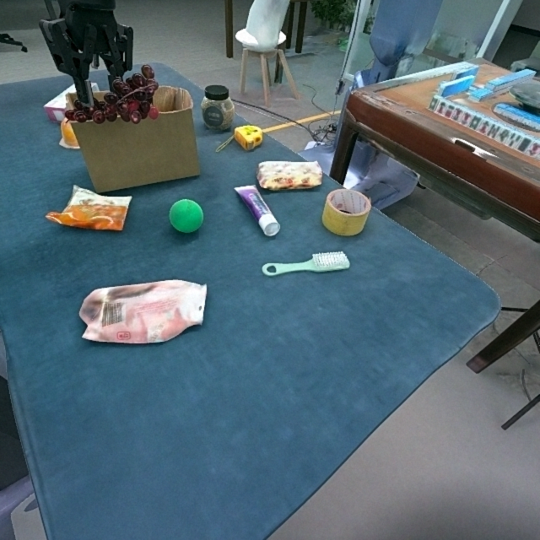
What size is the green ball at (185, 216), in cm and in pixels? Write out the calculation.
Physical span ≈ 6.3 cm
Edge pixels: (174, 227), (198, 204)
Span in pixels = √((198 - 174)² + (227 - 204)²) = 33 px
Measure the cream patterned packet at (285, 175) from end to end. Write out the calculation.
Physical span ≈ 15.3 cm
Edge pixels: (256, 176), (321, 175)
Span in pixels = √((321 - 256)² + (176 - 175)²) = 65 px
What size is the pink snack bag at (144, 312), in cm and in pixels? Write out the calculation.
Physical span ≈ 17.5 cm
Edge pixels: (82, 320), (204, 306)
Span in pixels = √((204 - 82)² + (320 - 306)²) = 123 px
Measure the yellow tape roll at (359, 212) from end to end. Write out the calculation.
Physical span ≈ 8.9 cm
Edge pixels: (324, 205), (366, 219)
Span in pixels = √((366 - 324)² + (219 - 205)²) = 44 px
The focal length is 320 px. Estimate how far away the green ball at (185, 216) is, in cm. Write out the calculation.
Depth = focal length · physical span / span in pixels = 320 · 6.3 / 33 = 61.1 cm
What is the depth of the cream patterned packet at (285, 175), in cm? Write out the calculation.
Depth = focal length · physical span / span in pixels = 320 · 15.3 / 65 = 75.3 cm
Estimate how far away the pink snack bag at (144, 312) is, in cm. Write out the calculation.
Depth = focal length · physical span / span in pixels = 320 · 17.5 / 123 = 45.5 cm
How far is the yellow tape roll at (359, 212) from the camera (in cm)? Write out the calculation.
Depth = focal length · physical span / span in pixels = 320 · 8.9 / 44 = 64.7 cm
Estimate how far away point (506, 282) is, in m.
1.63
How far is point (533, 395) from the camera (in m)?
1.24
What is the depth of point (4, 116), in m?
0.89
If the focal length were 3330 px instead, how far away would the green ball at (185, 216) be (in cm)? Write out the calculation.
Depth = focal length · physical span / span in pixels = 3330 · 6.3 / 33 = 635.7 cm
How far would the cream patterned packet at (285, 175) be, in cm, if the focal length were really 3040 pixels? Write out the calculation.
Depth = focal length · physical span / span in pixels = 3040 · 15.3 / 65 = 715.6 cm
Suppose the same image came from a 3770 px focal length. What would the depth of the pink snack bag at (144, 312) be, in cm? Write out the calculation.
Depth = focal length · physical span / span in pixels = 3770 · 17.5 / 123 = 536.4 cm
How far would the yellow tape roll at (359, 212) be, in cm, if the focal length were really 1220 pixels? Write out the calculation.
Depth = focal length · physical span / span in pixels = 1220 · 8.9 / 44 = 246.8 cm
